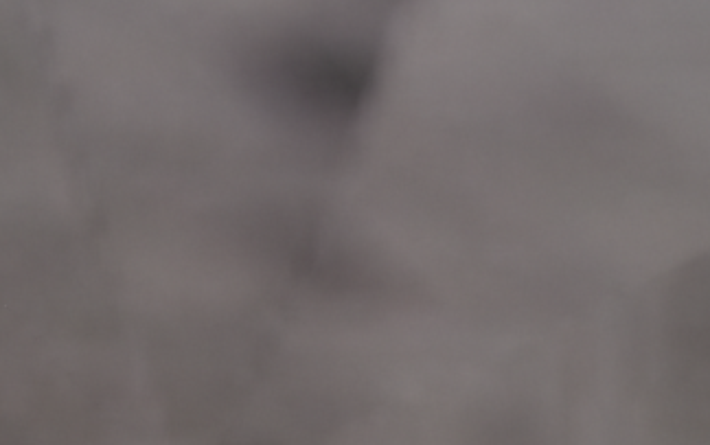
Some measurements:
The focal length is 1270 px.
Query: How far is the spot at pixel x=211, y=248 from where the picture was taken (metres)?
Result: 0.061 metres
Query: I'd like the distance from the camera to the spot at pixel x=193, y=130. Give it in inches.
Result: 2.3 inches
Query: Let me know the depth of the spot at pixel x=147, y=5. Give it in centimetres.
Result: 5.5 centimetres
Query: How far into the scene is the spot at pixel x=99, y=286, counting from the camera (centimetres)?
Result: 6.2 centimetres
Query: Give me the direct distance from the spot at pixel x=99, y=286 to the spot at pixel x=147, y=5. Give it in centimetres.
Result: 1.5 centimetres
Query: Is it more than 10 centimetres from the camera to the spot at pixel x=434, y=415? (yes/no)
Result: no
